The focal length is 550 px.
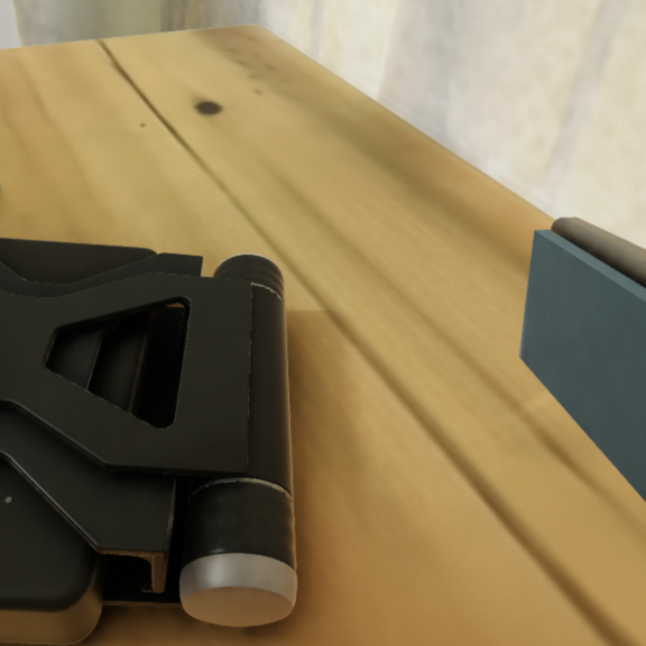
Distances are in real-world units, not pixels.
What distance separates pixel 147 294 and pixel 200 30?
0.290 m

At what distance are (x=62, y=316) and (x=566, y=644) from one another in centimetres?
12.8

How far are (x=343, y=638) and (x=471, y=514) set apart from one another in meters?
0.043

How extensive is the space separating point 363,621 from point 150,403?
69 millimetres

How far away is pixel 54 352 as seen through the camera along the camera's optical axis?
0.402 ft

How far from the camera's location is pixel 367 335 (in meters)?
0.180

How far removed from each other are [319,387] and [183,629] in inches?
2.68

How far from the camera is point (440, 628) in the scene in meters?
0.128

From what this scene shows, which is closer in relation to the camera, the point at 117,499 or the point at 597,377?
the point at 597,377

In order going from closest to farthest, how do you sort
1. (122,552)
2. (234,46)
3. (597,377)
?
(597,377)
(122,552)
(234,46)

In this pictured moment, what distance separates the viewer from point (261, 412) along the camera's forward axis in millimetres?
122

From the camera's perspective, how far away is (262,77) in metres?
0.307

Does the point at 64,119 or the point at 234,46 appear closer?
the point at 64,119

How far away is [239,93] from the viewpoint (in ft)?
0.944

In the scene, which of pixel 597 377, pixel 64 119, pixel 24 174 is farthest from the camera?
pixel 64 119

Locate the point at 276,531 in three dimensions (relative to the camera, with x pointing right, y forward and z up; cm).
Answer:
(-0.9, 10.8, -3.7)

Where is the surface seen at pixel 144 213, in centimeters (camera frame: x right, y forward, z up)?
(-7.0, 20.4, 4.3)

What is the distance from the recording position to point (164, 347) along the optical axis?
0.158 meters

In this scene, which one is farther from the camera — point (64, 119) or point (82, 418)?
point (64, 119)

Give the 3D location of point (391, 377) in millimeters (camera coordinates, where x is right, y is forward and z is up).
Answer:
(19, 171, -15)

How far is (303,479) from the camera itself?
14.4 cm

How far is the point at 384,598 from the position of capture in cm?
13.0

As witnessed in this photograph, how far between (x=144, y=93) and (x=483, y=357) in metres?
0.215
